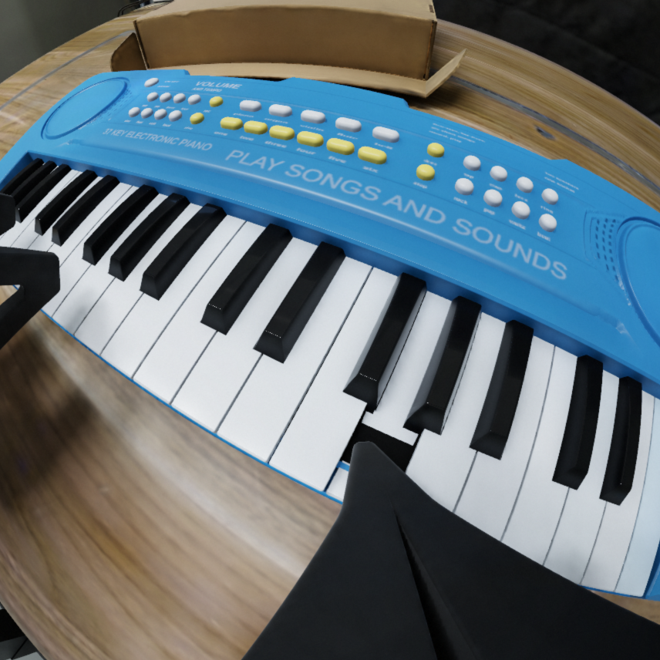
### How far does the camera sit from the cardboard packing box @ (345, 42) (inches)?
9.2in

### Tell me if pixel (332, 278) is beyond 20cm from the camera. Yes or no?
no

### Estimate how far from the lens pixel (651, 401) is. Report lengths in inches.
3.6in

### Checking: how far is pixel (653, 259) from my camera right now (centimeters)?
10.2cm

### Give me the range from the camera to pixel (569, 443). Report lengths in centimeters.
8.5cm

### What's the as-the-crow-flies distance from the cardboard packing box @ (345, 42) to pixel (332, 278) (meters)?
0.252m

